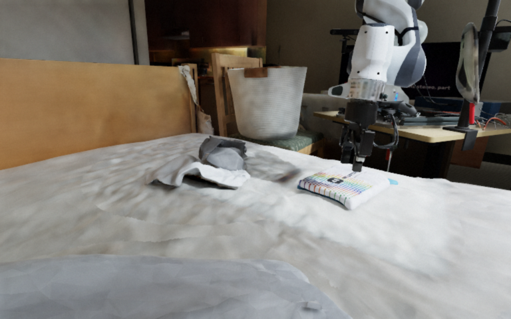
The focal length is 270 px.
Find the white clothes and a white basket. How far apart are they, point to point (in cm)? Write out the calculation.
White clothes: pixel (207, 170), depth ~ 75.5 cm
White basket: pixel (272, 95), depth ~ 128.7 cm
Difference in the image plane ~ 39.7 cm
Depth difference = 128.7 - 75.5 = 53.2 cm
Distance = sqrt(difference in the image plane**2 + depth difference**2) = sqrt(39.7**2 + 53.2**2) = 66.4 cm
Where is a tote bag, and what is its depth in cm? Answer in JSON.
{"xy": [203, 121], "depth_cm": 149.7}
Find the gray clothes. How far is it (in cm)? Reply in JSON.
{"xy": [225, 157], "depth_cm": 84.2}
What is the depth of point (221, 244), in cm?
51.8
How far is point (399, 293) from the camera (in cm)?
42.6
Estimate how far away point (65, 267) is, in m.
0.271
